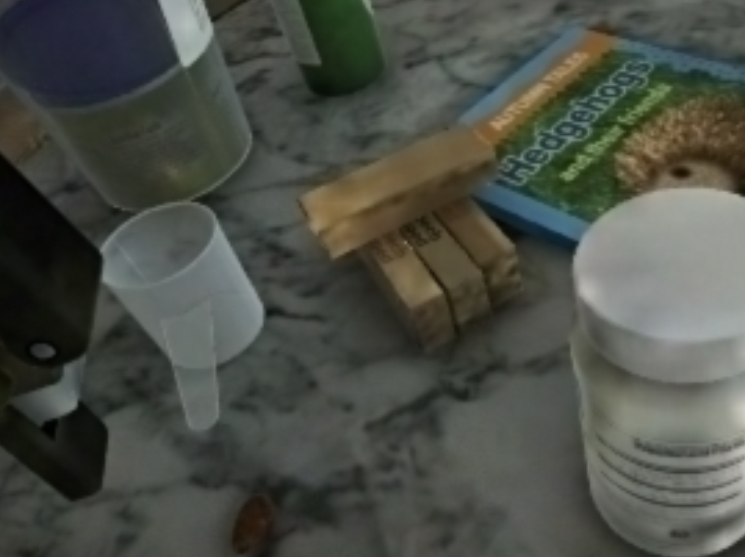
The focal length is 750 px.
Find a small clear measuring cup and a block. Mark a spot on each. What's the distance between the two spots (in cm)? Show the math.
Small clear measuring cup: at (173, 303), depth ≈ 27.0 cm
Block: at (444, 159), depth ≈ 29.0 cm
Offset in the image plane ≈ 11.2 cm
Depth offset = 29.0 − 27.0 = 2.0 cm
Distance = √(offset in the image plane² + depth offset²) = √(11.2² + 2.0²) = 11.4 cm
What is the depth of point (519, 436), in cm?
25.2
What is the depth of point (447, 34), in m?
0.436
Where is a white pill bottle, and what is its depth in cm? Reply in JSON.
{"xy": [699, 436], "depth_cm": 16.4}
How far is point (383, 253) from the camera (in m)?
0.285
